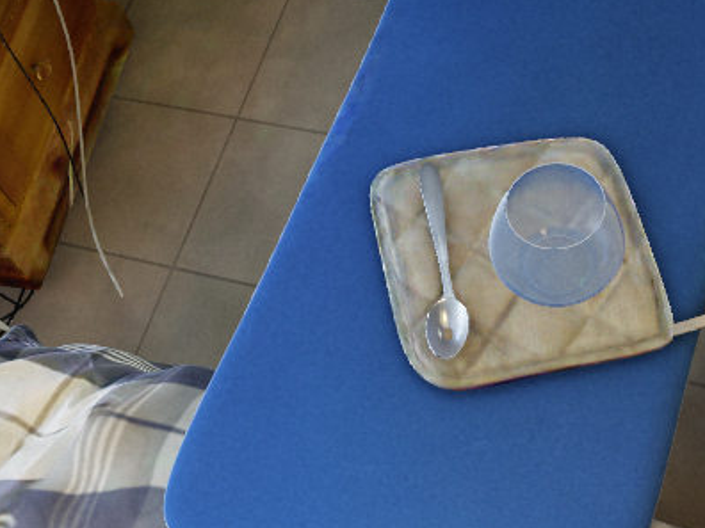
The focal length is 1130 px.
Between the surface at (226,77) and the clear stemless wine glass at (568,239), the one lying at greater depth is the surface at (226,77).
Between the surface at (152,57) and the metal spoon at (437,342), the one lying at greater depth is the surface at (152,57).
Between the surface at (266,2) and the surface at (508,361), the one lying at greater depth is the surface at (266,2).
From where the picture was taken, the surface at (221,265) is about two hundred centimetres away.
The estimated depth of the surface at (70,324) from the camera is one hundred ninety-nine centimetres.
